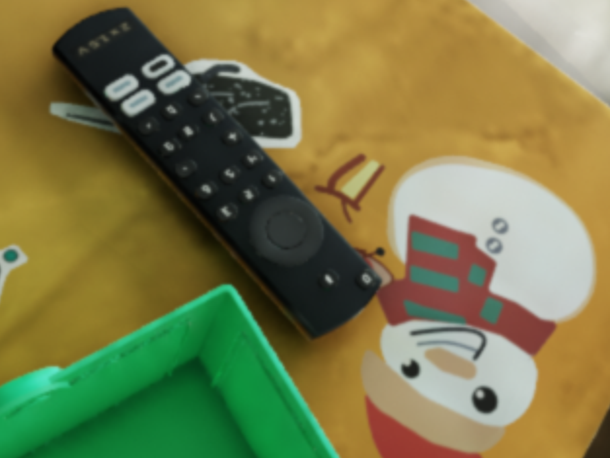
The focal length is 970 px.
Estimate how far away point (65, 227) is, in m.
0.354
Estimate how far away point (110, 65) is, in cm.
37.2
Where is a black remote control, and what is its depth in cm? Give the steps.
Pixel: (143, 80)
Edges: (81, 21), (352, 317)
Size in pixels = sqrt((352 - 81)^2 + (317 - 21)^2) = 401 px
Actual size: about 15.6 cm
Depth = focal length * actual size / size in pixels = 970 * 15.6 / 401 = 37.7 cm
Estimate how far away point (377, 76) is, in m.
0.427
